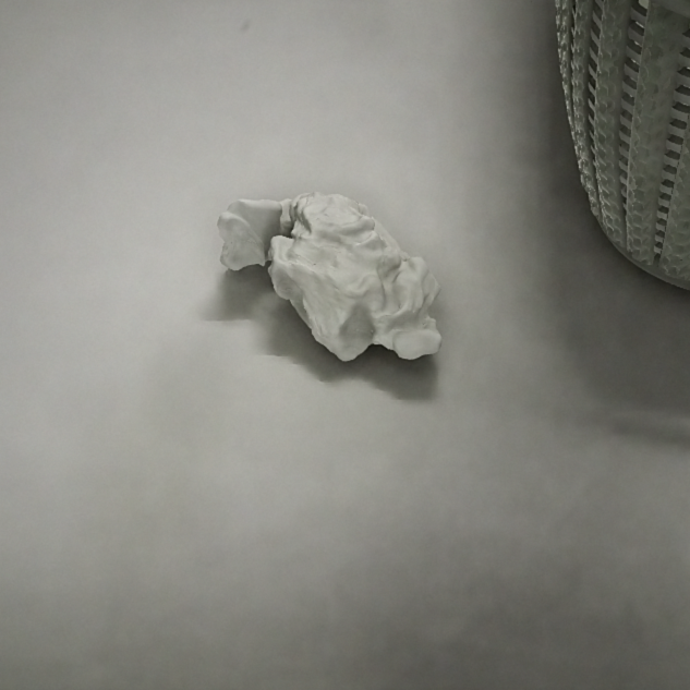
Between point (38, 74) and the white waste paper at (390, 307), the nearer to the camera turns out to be the white waste paper at (390, 307).
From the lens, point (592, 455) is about 14.3 in away.
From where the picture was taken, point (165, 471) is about 14.3 in away.
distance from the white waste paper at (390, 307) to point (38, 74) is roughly 5.0 in
